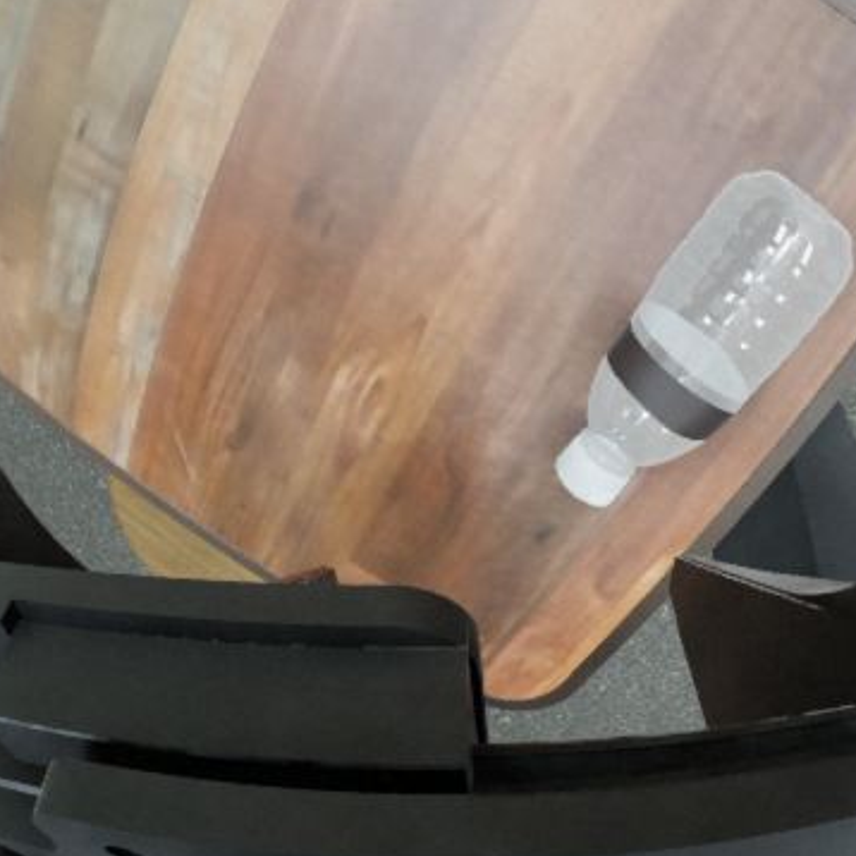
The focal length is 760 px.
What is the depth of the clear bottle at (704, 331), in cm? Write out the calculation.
Real span ≈ 6.0 cm
Edges: (650, 287), (763, 379)
Span in the image = √((763 − 650)² + (379 − 287)²) = 146 px
Depth = focal length × real span ÷ span in the image = 760 × 6.0 ÷ 146 = 31.2 cm
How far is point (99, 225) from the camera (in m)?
0.388
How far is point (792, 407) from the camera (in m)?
0.345
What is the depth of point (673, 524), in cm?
38.1
